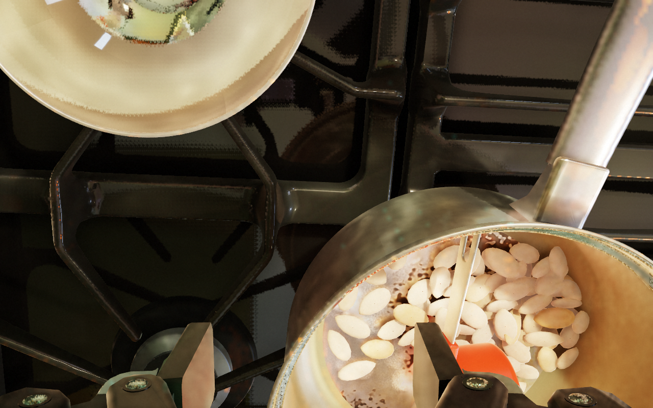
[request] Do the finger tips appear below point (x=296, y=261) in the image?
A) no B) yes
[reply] B
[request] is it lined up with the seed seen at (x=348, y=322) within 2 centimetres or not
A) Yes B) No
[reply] B
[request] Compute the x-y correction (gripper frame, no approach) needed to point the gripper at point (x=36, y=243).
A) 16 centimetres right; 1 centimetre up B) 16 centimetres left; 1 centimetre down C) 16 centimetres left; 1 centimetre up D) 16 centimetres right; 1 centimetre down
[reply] B
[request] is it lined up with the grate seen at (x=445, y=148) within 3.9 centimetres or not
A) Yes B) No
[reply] B
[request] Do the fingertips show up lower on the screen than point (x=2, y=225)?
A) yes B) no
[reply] A
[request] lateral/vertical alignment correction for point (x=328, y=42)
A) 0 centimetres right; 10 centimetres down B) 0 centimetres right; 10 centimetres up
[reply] B
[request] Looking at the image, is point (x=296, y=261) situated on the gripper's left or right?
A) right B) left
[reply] B
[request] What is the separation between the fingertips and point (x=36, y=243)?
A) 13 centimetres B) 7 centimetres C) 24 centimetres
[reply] C
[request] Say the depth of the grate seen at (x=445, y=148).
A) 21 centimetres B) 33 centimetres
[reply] B
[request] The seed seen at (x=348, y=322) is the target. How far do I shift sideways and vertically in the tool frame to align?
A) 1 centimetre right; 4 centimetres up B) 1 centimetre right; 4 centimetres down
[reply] B
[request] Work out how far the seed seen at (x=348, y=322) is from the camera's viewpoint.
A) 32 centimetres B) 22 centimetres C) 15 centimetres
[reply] A
